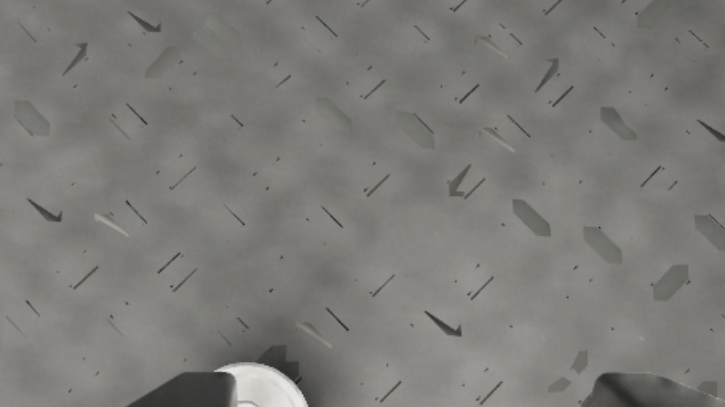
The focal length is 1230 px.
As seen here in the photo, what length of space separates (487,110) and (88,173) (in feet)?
0.160

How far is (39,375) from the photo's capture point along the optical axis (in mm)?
136

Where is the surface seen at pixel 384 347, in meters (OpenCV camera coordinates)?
(0.002, 0.016, 0.141)

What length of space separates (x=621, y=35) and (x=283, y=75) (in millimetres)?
43

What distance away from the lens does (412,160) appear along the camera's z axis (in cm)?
14.8

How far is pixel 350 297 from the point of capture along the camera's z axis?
0.142 m

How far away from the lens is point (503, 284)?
145 mm

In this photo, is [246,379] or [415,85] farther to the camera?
[415,85]

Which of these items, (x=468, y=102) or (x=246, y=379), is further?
(x=468, y=102)

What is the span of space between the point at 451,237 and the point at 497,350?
0.014 metres

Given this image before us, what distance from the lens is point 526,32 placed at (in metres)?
0.154

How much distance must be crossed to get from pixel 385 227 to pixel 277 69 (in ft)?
0.077

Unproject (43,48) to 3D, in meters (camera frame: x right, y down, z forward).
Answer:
(-0.039, -0.019, 0.147)

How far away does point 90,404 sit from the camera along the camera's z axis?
136 mm

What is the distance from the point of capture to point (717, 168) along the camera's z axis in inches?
5.97

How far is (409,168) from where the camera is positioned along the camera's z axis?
0.483 ft

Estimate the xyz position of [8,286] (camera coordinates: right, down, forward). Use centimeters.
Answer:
(-4.0, 1.0, 13.9)

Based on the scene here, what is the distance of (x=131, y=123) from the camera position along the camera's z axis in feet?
0.476

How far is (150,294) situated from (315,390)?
2.2 centimetres

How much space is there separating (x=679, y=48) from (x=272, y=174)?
0.054 meters
